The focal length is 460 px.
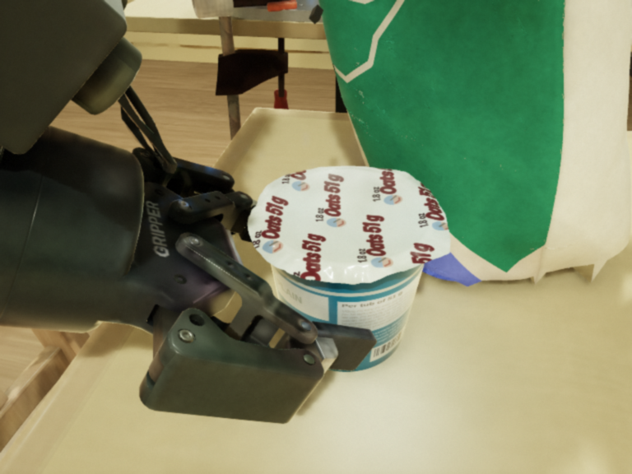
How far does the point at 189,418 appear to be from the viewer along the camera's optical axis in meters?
0.236

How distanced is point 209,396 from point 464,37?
19.4 cm

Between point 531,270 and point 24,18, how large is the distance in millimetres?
283

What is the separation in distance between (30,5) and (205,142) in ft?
6.995

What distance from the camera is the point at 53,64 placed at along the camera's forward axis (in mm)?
93

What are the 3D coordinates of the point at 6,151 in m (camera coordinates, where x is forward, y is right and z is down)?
(0.141, -0.094, -0.026)

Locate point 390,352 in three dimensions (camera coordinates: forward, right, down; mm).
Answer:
(259, 42, 64)

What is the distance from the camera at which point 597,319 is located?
11.06 inches

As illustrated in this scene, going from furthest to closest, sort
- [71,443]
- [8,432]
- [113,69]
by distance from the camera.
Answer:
[8,432], [71,443], [113,69]

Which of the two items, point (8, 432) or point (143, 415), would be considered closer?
point (143, 415)

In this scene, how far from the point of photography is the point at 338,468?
21.5 cm

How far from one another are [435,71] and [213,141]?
199.7cm

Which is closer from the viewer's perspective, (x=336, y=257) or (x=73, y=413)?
(x=336, y=257)

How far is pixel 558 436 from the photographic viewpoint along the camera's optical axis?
0.737 ft

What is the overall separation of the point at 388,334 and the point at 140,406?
0.134 metres

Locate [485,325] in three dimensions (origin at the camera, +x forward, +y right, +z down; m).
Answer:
(0.279, 0.102, 0.053)

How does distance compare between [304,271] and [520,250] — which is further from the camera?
[520,250]

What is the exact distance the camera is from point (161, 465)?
21.8 cm

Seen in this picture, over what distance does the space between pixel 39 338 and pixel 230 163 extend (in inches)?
13.59

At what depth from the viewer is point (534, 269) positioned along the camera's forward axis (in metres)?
0.289

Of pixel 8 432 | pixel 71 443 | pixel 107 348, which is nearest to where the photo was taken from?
pixel 71 443

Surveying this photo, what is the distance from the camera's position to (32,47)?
90 mm

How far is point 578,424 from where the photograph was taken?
0.229 metres
